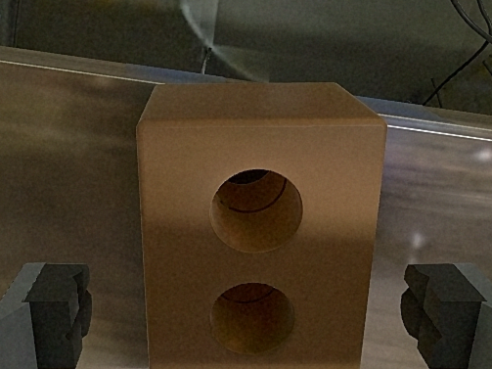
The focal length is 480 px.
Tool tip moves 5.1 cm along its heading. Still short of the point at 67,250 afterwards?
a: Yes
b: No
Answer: b
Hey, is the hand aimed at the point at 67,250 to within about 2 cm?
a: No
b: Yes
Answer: a
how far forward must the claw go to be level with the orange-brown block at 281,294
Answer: 0.6 cm
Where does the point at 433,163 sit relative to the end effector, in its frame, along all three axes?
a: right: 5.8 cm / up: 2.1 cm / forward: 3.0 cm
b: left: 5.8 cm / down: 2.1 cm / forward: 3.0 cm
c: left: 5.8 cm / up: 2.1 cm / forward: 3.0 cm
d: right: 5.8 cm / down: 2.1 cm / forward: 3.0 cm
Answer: a
